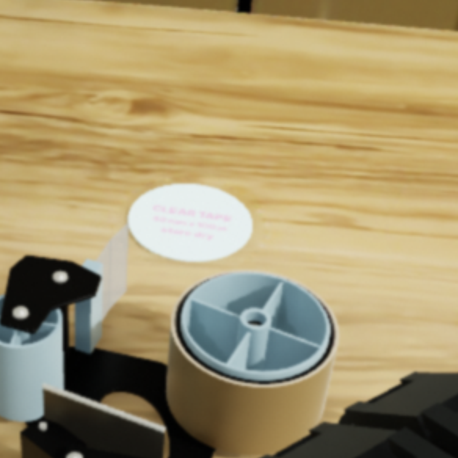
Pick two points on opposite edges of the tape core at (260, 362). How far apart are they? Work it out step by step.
Physical span ~ 7.7 cm
Edge pixels: (167, 356), (332, 368)
Span in pixels = sqrt((332 - 167)**2 + (368 - 356)**2) = 165 px
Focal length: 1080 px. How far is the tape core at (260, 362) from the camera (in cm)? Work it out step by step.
Distance from the camera = focal length * physical span / span in pixels = 1080 * 7.7 / 165 = 50.4 cm
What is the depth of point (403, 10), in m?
1.354
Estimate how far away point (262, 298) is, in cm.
54.8
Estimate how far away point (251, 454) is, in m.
0.518
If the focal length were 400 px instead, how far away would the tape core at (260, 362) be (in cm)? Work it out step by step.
Distance from the camera = focal length * physical span / span in pixels = 400 * 7.7 / 165 = 18.7 cm
